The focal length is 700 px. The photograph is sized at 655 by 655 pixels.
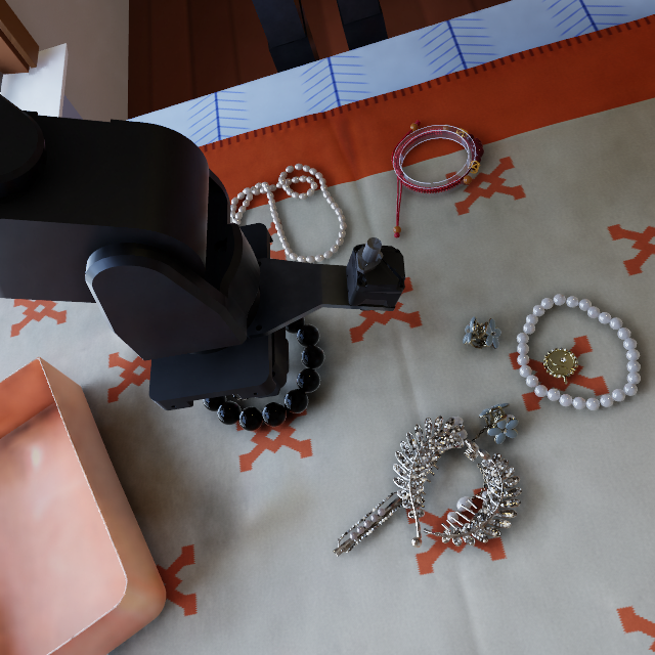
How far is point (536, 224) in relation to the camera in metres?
0.473

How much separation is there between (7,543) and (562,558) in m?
0.344

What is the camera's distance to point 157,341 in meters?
0.331

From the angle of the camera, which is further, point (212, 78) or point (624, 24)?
point (212, 78)

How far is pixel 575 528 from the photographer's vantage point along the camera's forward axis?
1.234 ft

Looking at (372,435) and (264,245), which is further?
(372,435)

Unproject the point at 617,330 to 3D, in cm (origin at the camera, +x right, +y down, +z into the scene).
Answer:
(17.6, 0.2, 42.3)

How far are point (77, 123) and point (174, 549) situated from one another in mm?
259

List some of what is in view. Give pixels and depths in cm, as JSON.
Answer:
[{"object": "pearl necklace", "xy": [286, 183], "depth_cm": 54.2}, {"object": "clear bangle", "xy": [441, 130], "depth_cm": 52.3}, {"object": "red cord bead bracelet", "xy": [478, 149], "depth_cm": 50.6}, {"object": "white pearl bracelet", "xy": [628, 343], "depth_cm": 41.0}, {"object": "round gold pendant charm", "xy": [562, 360], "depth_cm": 41.7}, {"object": "hair pin", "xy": [376, 519], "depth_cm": 39.9}]

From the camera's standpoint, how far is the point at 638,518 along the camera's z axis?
37.1 centimetres

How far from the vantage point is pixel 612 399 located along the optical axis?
39.8cm

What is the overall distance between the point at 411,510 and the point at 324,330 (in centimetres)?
14.0

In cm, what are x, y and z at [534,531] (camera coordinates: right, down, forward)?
(11.3, 11.1, 38.1)

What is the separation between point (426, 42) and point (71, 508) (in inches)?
17.92

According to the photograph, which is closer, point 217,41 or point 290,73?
point 290,73

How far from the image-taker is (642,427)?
0.393 m

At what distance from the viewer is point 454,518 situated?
0.386 m

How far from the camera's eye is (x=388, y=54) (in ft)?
1.940
